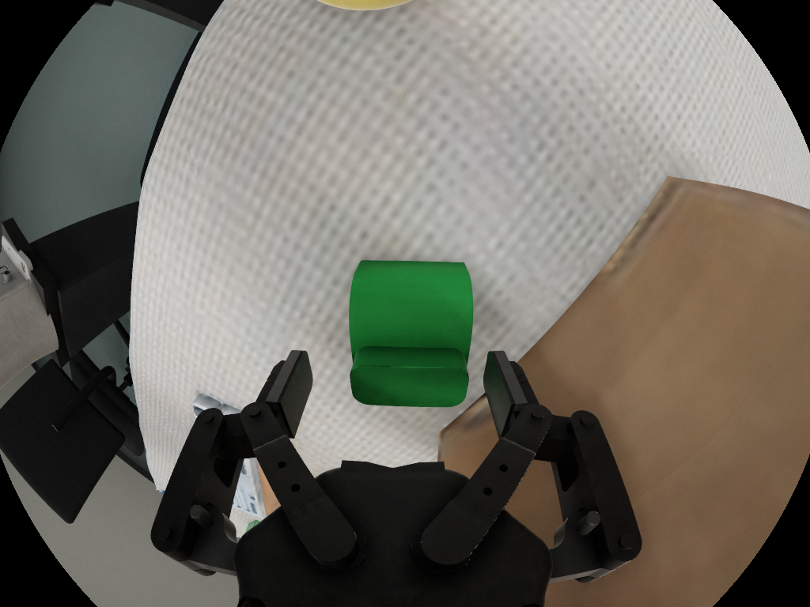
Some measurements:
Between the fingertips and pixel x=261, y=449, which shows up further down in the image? In the image, pixel x=261, y=449 appears further down.
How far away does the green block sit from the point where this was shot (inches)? Maybe 5.9 inches.
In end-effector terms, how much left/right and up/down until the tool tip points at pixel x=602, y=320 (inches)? I'd say 4.7 inches right and 0.5 inches up.
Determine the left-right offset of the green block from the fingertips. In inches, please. Probably 0.5 inches right.
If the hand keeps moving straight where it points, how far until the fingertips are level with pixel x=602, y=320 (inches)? Estimated 0.5 inches.
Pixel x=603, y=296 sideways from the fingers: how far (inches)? 5.0 inches right, roughly.
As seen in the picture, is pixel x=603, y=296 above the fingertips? Yes.
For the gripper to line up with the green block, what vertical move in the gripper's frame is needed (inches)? Go 0.2 inches up.
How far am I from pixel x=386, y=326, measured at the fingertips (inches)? I estimate 0.7 inches.
